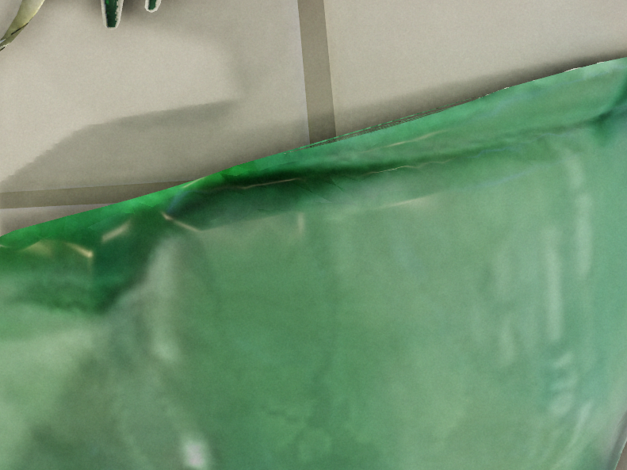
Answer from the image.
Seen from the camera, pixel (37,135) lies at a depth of fourteen centimetres.
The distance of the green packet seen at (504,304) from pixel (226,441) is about three centimetres.
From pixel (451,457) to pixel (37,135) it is six centimetres.
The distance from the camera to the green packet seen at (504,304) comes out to thirteen centimetres.
